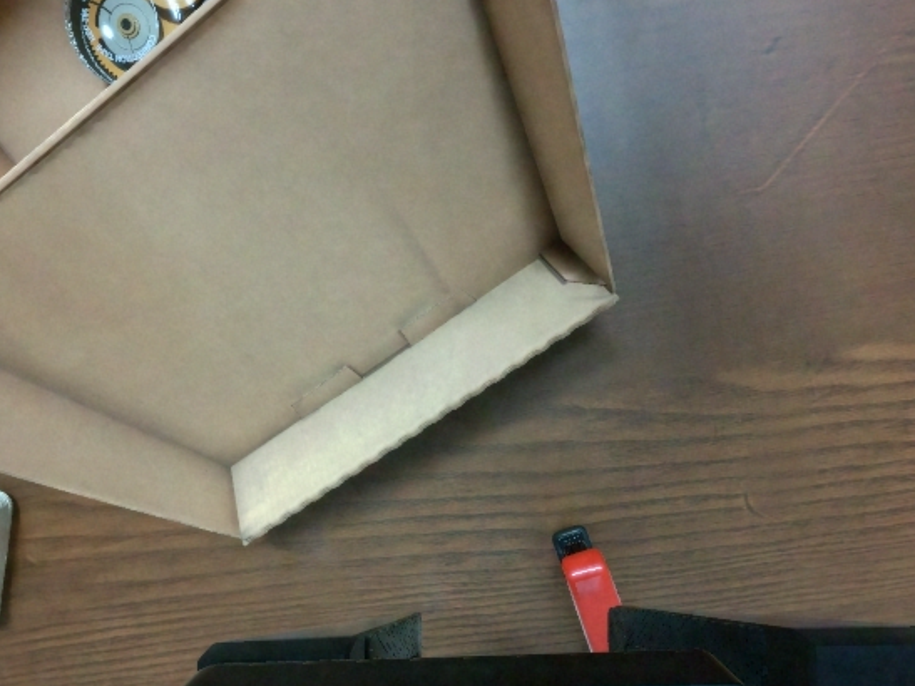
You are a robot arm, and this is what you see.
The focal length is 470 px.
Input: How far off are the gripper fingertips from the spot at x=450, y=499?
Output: 113 millimeters
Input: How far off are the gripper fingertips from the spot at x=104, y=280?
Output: 167 millimeters
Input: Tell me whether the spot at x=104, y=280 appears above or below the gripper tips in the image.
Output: above
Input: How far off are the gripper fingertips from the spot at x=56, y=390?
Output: 179 millimeters
